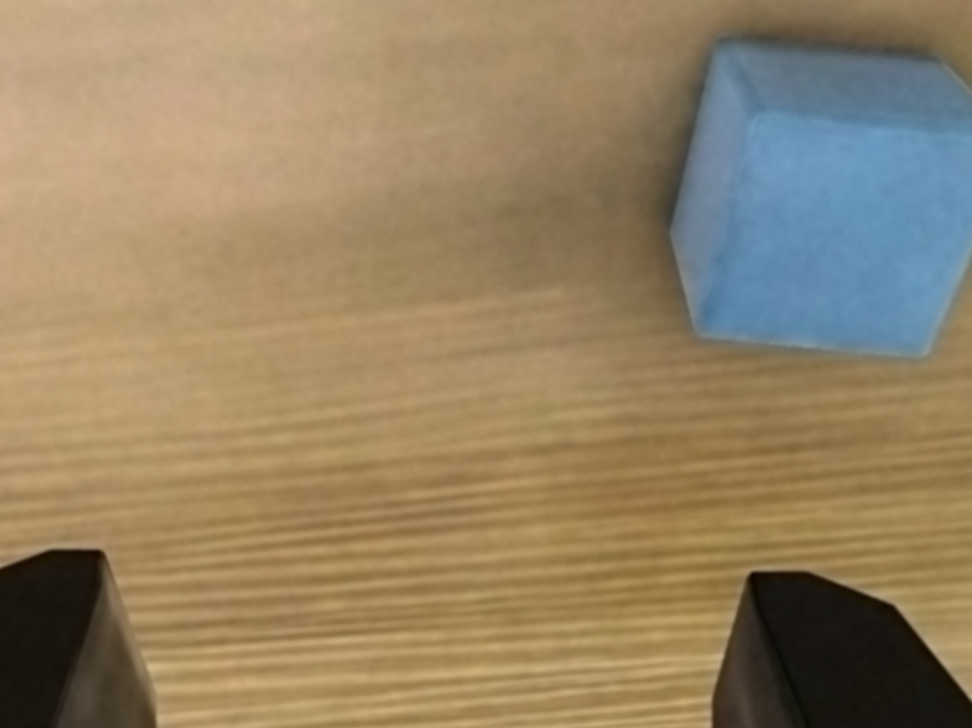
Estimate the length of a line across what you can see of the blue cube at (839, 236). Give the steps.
True size ≈ 3.7 cm
Opposite edges: (828, 349), (858, 49)
Apparent size = √((858 − 828)² + (349 − 49)²) = 301 px
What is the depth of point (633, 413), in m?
0.170
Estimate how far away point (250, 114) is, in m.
0.141
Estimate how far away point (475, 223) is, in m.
0.150
